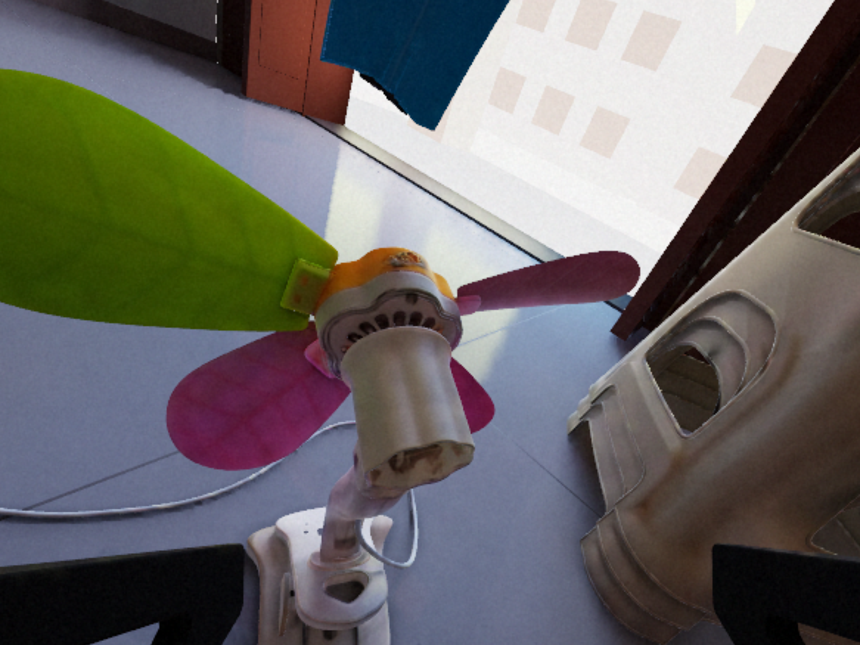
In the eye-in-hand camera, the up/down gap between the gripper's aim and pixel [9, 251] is 0.08 m up.
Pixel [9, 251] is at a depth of 0.12 m.
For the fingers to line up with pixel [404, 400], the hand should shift 0.03 m left.
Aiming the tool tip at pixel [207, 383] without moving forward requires 0.16 m left and 0.03 m up.
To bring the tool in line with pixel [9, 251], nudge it left.
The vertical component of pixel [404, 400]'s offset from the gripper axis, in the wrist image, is 0.03 m up.
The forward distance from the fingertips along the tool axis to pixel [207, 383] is 0.14 m.
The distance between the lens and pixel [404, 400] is 0.15 m.
